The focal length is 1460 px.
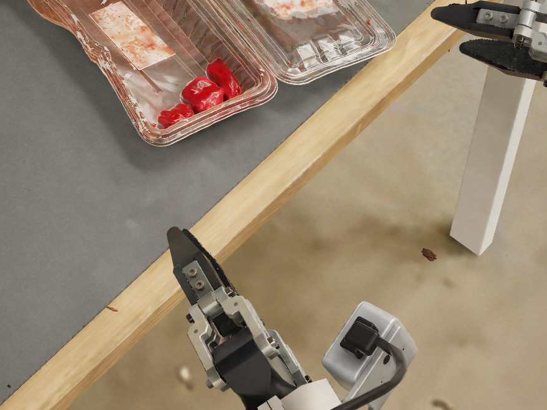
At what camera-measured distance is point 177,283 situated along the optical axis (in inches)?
35.92

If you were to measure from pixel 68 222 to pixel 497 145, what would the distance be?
832 mm

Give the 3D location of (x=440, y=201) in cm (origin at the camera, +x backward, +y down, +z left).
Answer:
(-186.8, -0.4, -21.3)

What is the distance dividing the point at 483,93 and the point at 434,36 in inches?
23.09

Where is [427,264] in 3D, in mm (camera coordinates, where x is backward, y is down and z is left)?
(-1813, 74, -191)

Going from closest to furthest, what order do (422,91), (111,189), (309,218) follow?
(111,189) < (309,218) < (422,91)

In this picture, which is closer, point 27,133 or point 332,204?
point 27,133

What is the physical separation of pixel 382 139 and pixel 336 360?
1.17 meters

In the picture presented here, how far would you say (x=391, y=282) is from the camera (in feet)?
5.89

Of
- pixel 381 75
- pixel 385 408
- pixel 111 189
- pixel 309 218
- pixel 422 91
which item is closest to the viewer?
pixel 111 189

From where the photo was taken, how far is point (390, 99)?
1.03 metres

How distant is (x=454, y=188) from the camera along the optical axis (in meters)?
1.88

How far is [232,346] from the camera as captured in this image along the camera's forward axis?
768mm

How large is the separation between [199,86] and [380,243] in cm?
87.6

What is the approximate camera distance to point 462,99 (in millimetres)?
1964

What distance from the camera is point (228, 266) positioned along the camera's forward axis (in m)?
1.78

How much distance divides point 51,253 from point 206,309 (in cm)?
16.2

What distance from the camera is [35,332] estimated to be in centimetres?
88.2

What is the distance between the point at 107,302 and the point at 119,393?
79.9cm

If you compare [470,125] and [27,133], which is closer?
[27,133]

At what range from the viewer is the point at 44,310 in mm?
890

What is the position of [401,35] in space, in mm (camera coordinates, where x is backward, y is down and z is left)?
(-1042, -121, -91)
